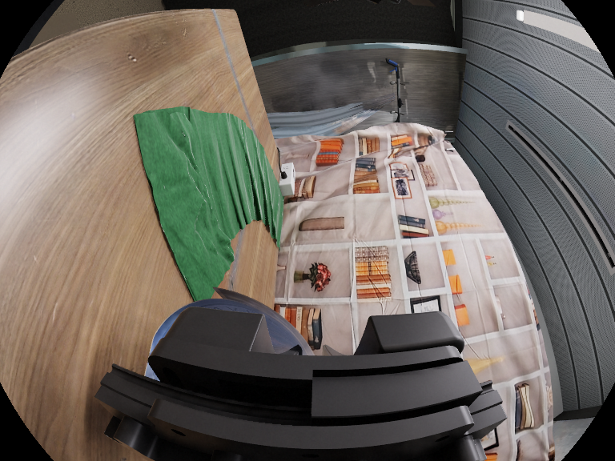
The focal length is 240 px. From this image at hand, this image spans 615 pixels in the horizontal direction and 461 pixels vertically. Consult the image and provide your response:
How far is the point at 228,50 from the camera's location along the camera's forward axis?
467 mm

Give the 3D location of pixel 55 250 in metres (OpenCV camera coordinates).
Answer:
(-0.200, 0.016, 0.110)

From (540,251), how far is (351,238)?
148.6 centimetres

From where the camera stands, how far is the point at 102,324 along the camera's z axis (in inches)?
5.74

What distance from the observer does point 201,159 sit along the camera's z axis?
14.05 inches

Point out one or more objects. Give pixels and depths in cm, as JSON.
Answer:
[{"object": "green strip", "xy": [208, 164], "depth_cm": 38.3}]

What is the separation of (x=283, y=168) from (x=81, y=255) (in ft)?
2.882

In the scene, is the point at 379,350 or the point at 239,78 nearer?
the point at 379,350

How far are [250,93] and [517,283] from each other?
107.4 centimetres

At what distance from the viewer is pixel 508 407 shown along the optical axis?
35.6 cm

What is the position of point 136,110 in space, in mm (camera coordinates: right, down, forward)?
(-205, -144, 206)

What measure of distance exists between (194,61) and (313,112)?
64.81 inches

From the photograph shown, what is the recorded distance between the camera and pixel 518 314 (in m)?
0.506

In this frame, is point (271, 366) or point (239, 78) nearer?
point (271, 366)

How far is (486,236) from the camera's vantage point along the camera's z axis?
68.4cm

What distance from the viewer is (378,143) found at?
105.1 centimetres

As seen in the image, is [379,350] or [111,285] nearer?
[379,350]

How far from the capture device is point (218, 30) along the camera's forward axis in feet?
1.308
